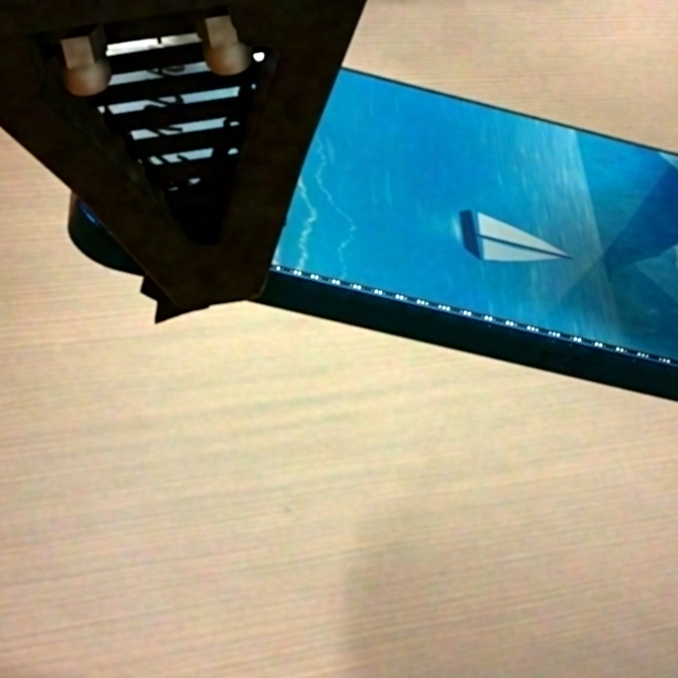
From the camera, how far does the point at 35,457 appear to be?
484 mm

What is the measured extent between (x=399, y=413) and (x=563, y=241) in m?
0.117

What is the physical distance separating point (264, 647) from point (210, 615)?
0.041ft

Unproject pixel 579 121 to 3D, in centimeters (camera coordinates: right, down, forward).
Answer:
(7.1, -6.4, 67.8)

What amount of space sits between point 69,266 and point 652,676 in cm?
16.4

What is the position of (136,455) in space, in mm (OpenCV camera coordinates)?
(-43, 25, 495)

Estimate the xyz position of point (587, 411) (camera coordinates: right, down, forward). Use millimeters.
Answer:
(61, 18, 564)

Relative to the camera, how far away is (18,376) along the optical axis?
50.3cm

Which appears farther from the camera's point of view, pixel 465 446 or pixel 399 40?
pixel 399 40

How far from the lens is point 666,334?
1.362ft

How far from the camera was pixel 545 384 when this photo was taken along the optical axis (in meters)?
0.567

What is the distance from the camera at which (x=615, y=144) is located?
46.6cm

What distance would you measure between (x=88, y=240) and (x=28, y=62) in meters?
0.058

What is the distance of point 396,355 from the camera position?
1.823 ft

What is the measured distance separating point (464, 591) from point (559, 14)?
284mm

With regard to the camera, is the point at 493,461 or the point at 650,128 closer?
the point at 493,461

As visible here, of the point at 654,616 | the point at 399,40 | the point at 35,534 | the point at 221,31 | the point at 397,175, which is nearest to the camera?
the point at 221,31

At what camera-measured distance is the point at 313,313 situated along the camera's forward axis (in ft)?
1.304

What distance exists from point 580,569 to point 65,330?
127 mm

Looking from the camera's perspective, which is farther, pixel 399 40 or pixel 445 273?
pixel 399 40

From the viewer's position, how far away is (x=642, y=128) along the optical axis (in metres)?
0.687

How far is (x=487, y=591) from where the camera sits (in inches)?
19.62

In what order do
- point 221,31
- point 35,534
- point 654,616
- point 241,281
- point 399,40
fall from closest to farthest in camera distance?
point 221,31
point 241,281
point 35,534
point 654,616
point 399,40
